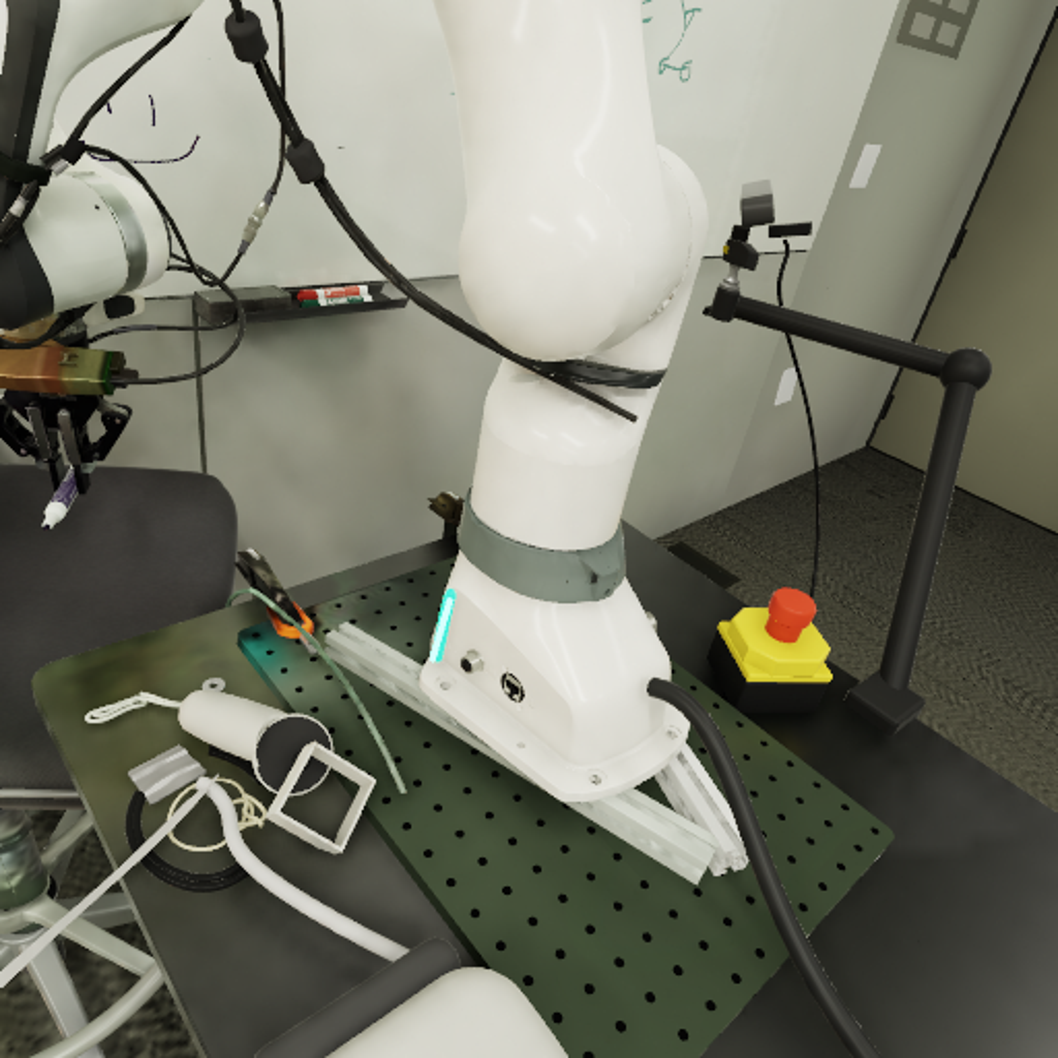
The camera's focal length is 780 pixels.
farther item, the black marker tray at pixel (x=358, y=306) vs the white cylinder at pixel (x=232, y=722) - The black marker tray
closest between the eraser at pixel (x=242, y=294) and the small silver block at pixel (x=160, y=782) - The small silver block
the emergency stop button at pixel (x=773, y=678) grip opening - 4 inches
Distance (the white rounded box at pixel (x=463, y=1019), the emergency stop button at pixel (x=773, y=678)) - 16 inches
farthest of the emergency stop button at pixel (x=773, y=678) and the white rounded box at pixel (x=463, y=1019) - The emergency stop button
